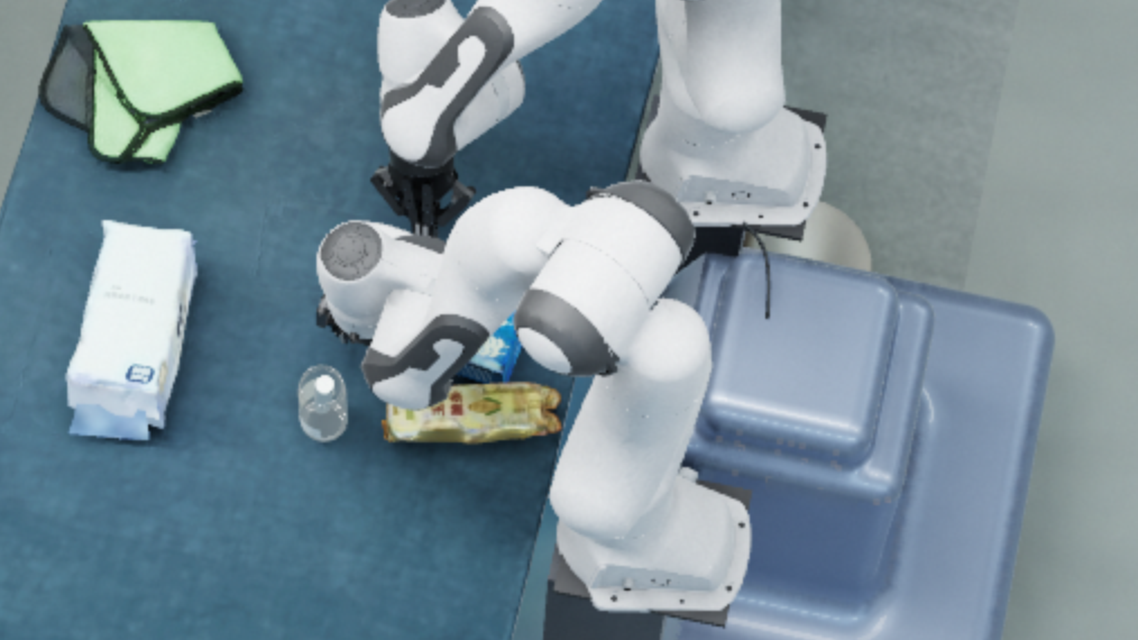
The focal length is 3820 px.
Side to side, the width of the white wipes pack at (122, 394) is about 12 cm.
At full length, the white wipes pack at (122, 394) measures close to 25 cm.
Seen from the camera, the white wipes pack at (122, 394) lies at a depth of 438 cm.
